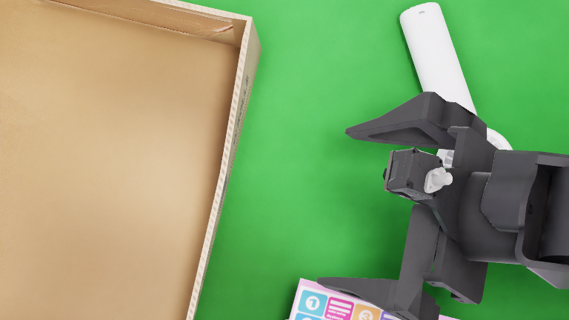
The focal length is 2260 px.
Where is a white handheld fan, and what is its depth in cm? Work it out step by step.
Location: (440, 75)
Edges: (416, 70), (456, 56)
Size in the image = sqrt((456 - 416)^2 + (70 - 56)^2) = 42 px
Actual size ≈ 3.0 cm
Distance from the camera = focal length * actual size / size in the image = 2260 * 3.0 / 42 = 161.4 cm
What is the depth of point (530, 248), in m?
1.400
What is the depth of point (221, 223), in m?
1.610
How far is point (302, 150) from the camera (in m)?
1.619
